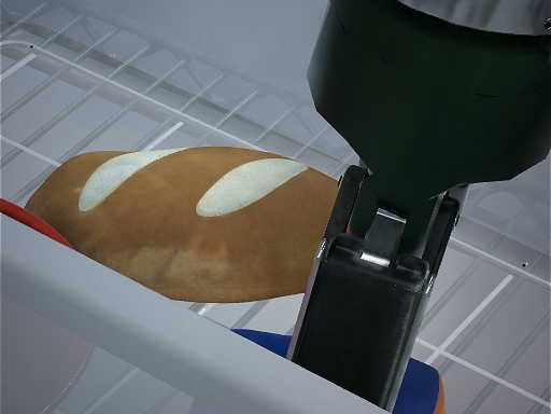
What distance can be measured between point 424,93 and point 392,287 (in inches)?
2.09

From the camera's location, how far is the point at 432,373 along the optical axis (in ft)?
2.378

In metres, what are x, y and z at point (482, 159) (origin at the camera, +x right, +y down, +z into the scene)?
(0.057, -0.013, 0.612)

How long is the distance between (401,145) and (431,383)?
135 millimetres

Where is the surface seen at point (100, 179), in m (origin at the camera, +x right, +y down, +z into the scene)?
(-0.068, -0.011, 0.855)

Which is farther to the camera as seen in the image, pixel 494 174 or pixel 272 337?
pixel 272 337

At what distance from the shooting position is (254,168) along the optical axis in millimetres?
858

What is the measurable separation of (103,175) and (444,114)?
279 millimetres

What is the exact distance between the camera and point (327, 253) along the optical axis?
0.599 meters

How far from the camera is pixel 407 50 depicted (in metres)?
0.593

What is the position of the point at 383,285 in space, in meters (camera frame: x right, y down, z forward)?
(0.029, 0.021, 0.597)

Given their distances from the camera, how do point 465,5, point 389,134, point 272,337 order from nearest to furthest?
point 465,5 < point 389,134 < point 272,337

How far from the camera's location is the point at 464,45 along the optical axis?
588 mm

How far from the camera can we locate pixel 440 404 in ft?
2.355

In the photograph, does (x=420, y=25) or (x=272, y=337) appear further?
(x=272, y=337)

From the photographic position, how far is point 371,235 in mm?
613

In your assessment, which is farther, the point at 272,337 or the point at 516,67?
the point at 272,337

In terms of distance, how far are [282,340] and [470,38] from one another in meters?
0.182

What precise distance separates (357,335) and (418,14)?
3.50 inches

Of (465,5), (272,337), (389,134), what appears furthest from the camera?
(272,337)

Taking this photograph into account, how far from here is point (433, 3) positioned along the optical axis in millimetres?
574

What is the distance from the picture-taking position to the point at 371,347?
1.988 feet

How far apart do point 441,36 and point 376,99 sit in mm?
29
